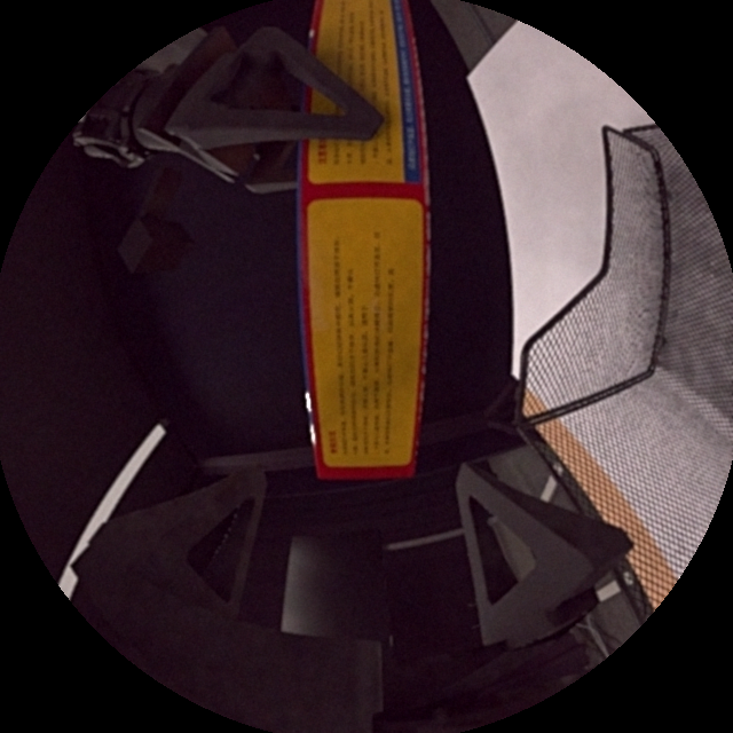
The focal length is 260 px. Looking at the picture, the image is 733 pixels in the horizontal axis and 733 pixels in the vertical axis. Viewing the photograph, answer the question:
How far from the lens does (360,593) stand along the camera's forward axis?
98.1 cm

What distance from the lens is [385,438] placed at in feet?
0.41

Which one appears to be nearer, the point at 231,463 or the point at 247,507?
the point at 247,507

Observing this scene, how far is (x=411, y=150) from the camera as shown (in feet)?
0.26

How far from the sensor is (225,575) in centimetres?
6.6

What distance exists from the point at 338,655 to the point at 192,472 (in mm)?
1789

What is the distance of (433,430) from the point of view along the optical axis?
1.26 metres

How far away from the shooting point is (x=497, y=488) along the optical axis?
0.07 meters

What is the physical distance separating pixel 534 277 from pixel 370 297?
300 mm

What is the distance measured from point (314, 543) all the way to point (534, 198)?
5.752ft

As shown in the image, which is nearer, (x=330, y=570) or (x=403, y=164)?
(x=403, y=164)

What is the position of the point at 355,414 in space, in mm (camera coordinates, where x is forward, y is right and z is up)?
(120, -5, -22)

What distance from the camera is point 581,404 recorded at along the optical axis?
0.405 feet

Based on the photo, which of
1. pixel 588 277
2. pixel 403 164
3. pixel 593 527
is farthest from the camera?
pixel 588 277

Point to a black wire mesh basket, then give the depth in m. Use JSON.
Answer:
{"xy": [603, 273], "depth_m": 0.090}

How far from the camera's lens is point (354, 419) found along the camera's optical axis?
0.12 meters

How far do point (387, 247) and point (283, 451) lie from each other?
1.42 meters

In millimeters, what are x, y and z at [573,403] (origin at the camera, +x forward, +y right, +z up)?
(125, 128, -23)
